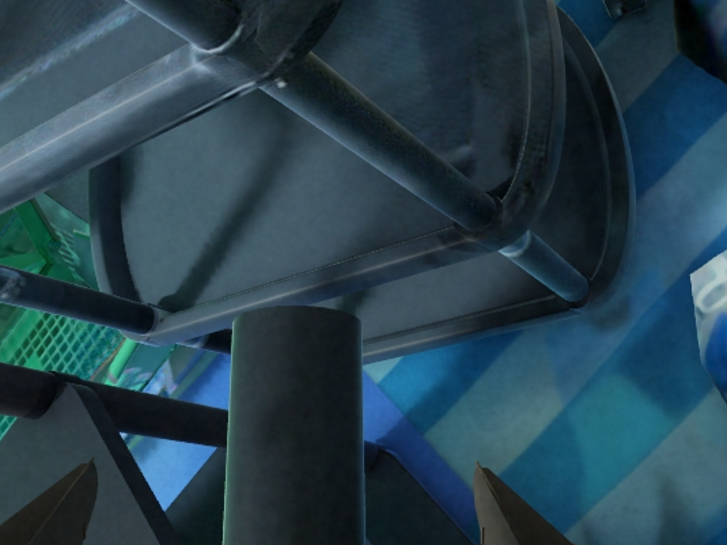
From the viewpoint of this photo, the dark grey tube at pixel <296, 485> is 130 mm away.
From the viewpoint of this photo, pixel <379, 122> is 352 mm away.
From the viewpoint of this photo, pixel <42, 26> is 373 mm away.
From the viewpoint of this photo, pixel <288, 95> is 307 mm away.
From the viewpoint of this photo, pixel <181, 254> is 632 mm away.
From the viewpoint of this photo, pixel <258, 68> is 281 mm away.
The estimated depth of pixel <264, 458> from the camera is 133 mm.
The distance from the camera to pixel <269, 242> comes out to 584 mm.
